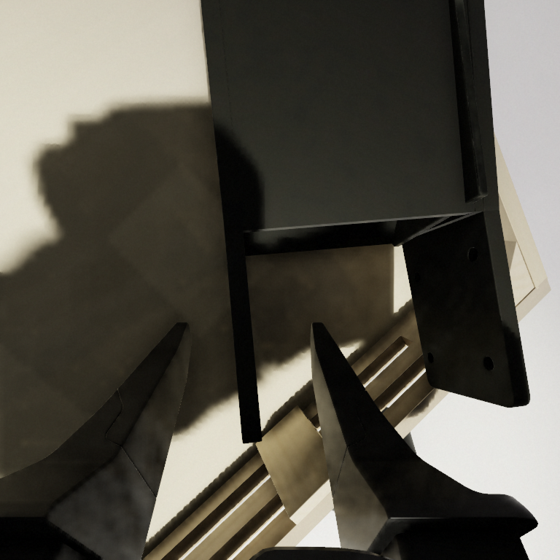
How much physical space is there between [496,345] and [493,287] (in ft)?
0.06

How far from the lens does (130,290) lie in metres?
0.15

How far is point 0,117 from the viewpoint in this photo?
12.5 centimetres

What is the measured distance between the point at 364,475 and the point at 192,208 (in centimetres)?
12.1

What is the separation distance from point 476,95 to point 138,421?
141mm

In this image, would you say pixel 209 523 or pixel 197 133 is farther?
pixel 209 523

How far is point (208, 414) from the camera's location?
0.18 metres

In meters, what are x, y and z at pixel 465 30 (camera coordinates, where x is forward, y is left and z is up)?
(0.108, -0.057, 0.077)

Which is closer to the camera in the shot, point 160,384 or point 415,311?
point 160,384

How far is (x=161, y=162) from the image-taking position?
0.479 ft

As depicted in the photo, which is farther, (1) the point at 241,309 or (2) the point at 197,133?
(2) the point at 197,133

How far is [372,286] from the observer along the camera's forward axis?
0.643 ft

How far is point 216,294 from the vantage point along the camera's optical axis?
0.17 metres

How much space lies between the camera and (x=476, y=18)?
0.11 m

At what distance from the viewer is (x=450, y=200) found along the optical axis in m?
0.11

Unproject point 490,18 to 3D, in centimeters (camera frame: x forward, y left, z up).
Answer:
(19.1, -11.5, 14.3)

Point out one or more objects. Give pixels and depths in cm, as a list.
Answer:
- black angular holder (345, 111): 10.9 cm

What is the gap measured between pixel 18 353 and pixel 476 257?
179 millimetres
